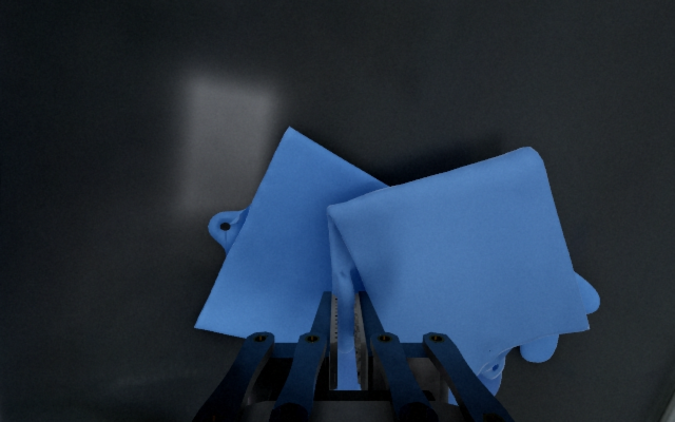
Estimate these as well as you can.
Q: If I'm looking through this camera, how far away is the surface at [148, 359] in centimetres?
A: Roughly 21.5 cm.
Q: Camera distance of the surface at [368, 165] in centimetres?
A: Roughly 21.5 cm.
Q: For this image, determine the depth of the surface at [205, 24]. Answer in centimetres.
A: Roughly 17.2 cm.
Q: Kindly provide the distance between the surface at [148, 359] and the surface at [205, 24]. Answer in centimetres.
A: Roughly 19.1 cm.
